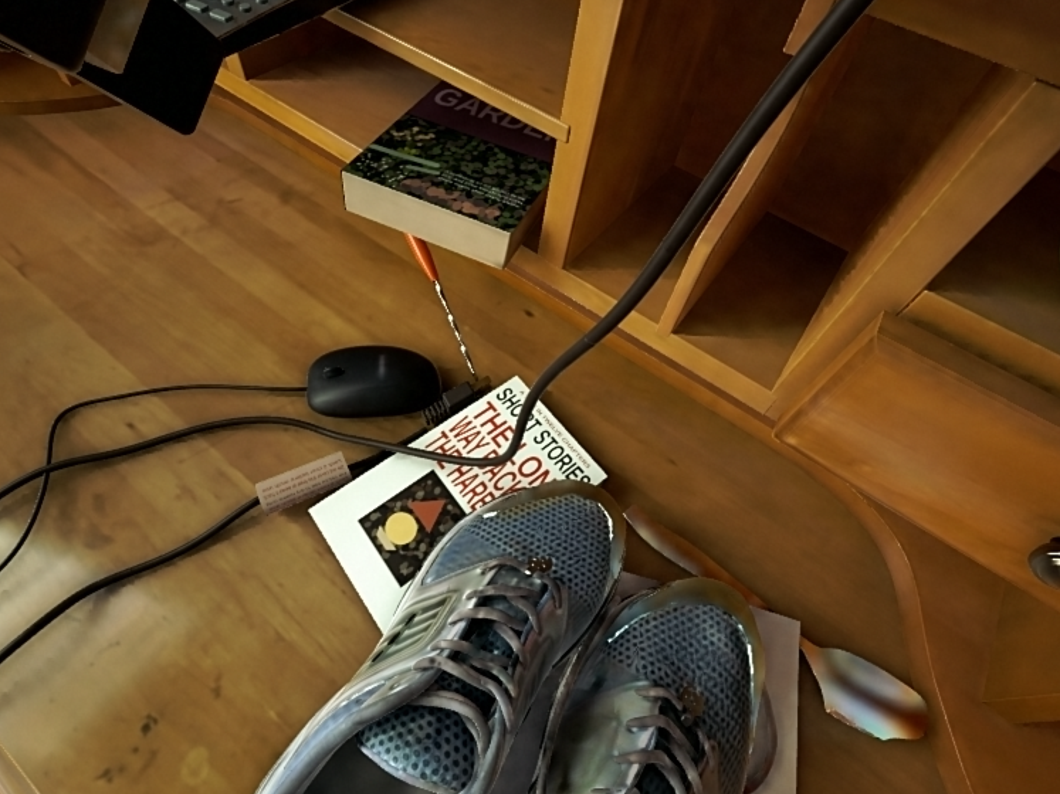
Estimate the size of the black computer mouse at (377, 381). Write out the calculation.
Physical span ≈ 10.2 cm
Edge pixels: (306, 381), (440, 381)
Span in pixels = 440 − 306 = 134 px
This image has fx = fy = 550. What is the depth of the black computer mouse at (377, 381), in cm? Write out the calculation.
Distance from the camera = focal length × physical span / span in pixels = 550 × 10.2 / 134 = 41.9 cm
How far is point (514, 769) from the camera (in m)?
0.310
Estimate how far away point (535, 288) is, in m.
0.498
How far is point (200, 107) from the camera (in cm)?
12.0
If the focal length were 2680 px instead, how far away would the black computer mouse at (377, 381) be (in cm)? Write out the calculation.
Distance from the camera = focal length × physical span / span in pixels = 2680 × 10.2 / 134 = 204.0 cm
